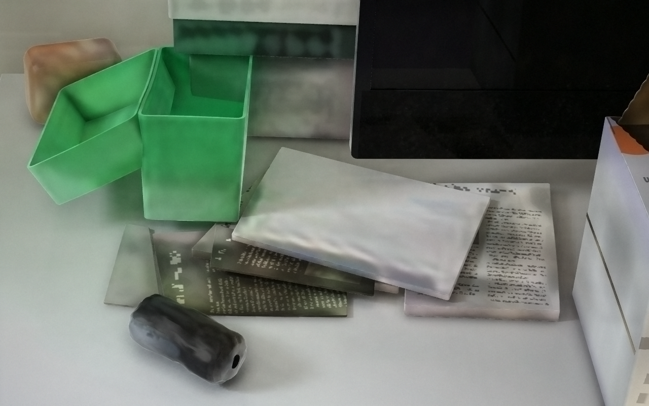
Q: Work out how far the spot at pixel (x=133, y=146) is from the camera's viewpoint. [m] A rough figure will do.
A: 0.87m
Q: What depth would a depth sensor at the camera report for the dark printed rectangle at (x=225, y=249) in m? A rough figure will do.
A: 0.87m
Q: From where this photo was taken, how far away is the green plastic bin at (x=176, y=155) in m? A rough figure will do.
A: 0.87m
